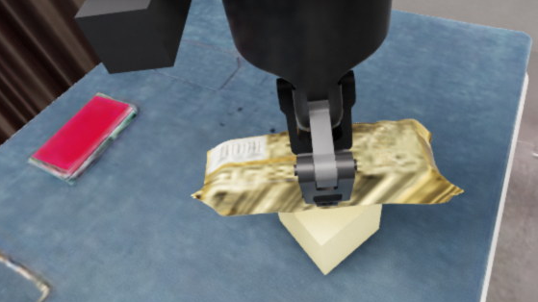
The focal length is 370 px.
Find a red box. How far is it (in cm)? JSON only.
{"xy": [98, 114], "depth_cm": 50.1}
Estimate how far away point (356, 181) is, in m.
0.24
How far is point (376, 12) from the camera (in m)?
0.14
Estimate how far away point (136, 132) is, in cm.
49.1
